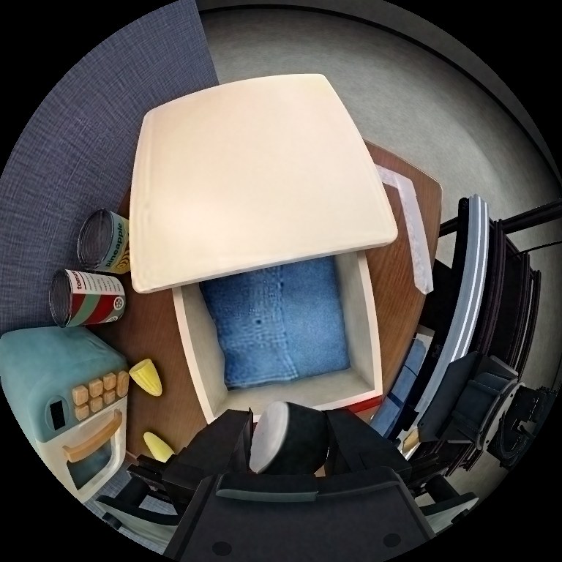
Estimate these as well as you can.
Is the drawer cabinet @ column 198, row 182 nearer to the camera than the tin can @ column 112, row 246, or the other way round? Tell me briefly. The drawer cabinet, I think.
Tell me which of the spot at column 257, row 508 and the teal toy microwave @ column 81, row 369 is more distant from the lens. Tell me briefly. My answer is the teal toy microwave @ column 81, row 369.
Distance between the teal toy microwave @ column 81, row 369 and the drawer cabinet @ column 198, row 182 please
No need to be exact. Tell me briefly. About 19 cm apart.
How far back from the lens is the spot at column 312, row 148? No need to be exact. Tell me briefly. Approximately 10 cm.
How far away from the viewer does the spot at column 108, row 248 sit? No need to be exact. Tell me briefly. Close to 14 cm.
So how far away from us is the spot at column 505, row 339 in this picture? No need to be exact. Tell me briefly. 23 cm or so.
